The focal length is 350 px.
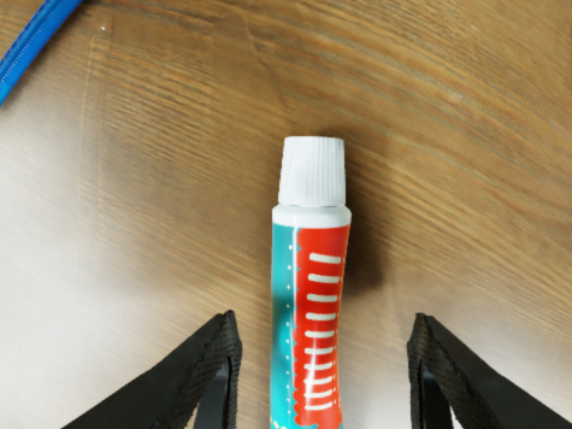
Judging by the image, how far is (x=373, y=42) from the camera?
0.316 feet

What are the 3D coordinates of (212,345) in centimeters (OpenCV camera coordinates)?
(-1.6, 2.7, 7.0)

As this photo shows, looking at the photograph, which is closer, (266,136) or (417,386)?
(417,386)

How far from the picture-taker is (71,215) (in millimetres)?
112

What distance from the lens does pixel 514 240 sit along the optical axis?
100 millimetres

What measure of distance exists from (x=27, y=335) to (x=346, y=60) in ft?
0.547

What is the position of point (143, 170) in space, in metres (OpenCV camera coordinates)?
(-0.046, -0.014, 0.108)

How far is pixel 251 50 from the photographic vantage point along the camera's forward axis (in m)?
0.100

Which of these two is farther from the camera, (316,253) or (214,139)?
(214,139)

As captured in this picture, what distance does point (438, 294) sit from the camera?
0.104 meters

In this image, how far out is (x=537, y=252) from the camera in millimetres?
99

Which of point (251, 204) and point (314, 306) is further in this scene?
point (251, 204)

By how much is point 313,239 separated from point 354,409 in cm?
7.2

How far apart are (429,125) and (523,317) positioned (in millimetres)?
76

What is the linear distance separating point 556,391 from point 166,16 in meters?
0.208

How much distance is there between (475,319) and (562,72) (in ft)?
0.308

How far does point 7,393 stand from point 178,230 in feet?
0.480

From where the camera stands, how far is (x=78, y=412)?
0.126 m

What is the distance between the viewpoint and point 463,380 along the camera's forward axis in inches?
2.05

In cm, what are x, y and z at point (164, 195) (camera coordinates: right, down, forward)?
(-3.9, -0.6, 10.8)

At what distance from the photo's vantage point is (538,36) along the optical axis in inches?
3.52
